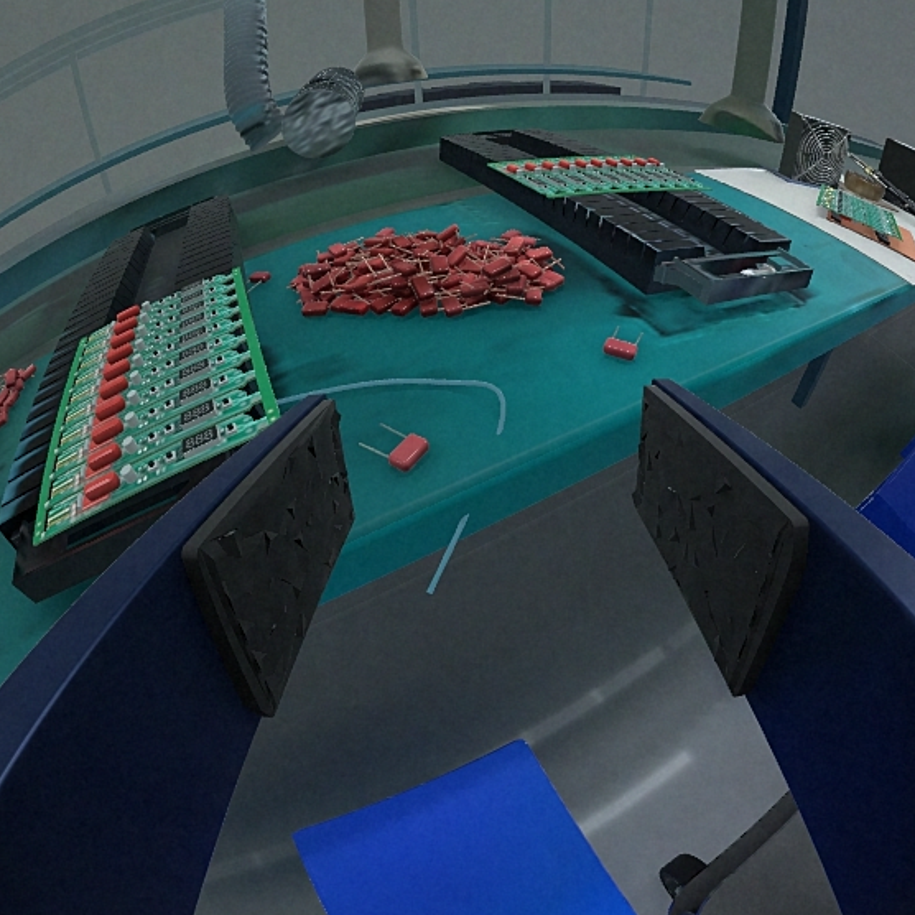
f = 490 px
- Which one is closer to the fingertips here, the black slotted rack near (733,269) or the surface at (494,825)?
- The black slotted rack near (733,269).
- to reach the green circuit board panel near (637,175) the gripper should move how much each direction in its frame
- Right by 130 mm, then up by 118 mm, then forward by 342 mm.
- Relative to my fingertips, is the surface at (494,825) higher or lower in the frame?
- Lower.
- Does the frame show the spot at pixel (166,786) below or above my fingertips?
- Below.
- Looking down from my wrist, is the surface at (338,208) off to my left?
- Yes.
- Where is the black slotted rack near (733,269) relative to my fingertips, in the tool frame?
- Right by 165 mm, then up by 41 mm, then forward by 224 mm.
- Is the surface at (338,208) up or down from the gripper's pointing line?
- Up.
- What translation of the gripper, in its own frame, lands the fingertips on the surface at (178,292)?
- Left by 191 mm, then up by 34 mm, then forward by 187 mm.
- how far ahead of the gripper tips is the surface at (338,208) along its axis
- Approximately 407 mm.
